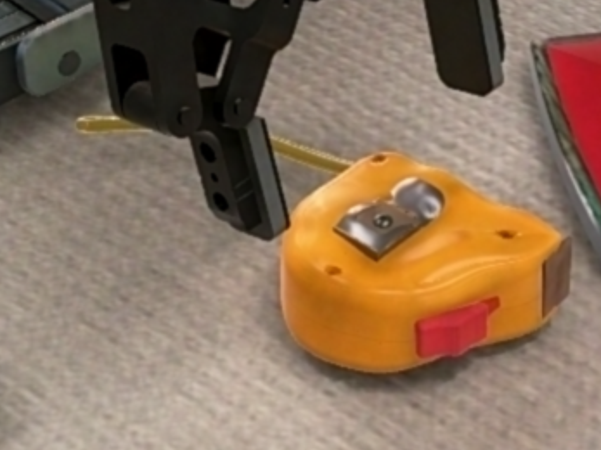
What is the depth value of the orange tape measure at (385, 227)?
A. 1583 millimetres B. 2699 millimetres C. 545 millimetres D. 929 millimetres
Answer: C
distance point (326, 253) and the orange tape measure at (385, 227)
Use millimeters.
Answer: 20 millimetres.
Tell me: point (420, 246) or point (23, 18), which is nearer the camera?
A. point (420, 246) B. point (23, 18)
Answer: A
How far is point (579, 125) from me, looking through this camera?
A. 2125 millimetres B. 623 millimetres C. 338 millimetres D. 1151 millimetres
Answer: B
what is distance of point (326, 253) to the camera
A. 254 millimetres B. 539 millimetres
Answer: B
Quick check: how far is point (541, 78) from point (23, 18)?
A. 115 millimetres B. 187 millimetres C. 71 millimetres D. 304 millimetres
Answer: B
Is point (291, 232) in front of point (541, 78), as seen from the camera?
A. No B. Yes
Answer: B
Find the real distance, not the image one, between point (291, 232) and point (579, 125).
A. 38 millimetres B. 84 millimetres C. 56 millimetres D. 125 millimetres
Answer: D
